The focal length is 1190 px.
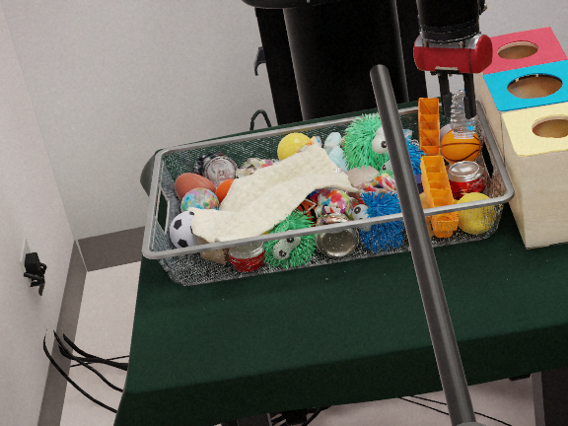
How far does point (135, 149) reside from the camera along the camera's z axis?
3.043m

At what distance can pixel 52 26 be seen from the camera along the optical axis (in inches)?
112.53

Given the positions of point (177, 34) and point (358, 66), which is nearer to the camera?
point (358, 66)

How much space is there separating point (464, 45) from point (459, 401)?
36.25 inches

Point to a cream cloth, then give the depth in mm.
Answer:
(265, 194), 1727 mm

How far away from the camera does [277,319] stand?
161.0 centimetres

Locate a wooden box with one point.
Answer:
[564, 169]

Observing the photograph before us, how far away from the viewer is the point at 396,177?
914mm

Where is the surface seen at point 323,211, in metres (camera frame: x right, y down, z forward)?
(0.058, -0.002, 1.720)

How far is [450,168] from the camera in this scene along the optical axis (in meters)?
1.779

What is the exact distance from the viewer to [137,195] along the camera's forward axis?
3110 mm

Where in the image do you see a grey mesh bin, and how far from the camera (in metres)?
(174,202), 1.932 metres

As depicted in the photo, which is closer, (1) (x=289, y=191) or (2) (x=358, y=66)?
(1) (x=289, y=191)

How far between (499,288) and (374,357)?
202 mm

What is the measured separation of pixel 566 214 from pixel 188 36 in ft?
4.883

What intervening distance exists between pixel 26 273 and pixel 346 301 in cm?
117.3

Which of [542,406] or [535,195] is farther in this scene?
[542,406]

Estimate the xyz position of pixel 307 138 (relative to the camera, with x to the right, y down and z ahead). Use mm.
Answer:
(36, -117, 1881)

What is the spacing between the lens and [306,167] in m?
1.786

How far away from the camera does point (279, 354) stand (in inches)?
60.74
